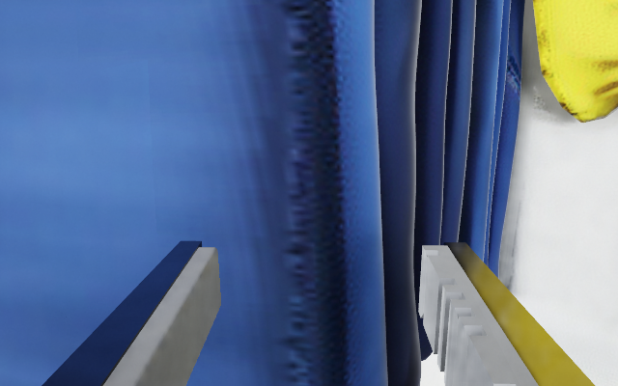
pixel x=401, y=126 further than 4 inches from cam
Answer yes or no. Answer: yes
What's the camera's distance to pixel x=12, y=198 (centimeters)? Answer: 12.3 centimeters
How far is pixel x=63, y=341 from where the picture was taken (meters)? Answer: 0.126 meters
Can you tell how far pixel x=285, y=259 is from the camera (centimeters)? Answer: 10.7 centimeters
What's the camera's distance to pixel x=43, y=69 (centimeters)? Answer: 11.6 centimeters
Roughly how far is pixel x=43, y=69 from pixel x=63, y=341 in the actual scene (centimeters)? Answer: 7.1 centimeters
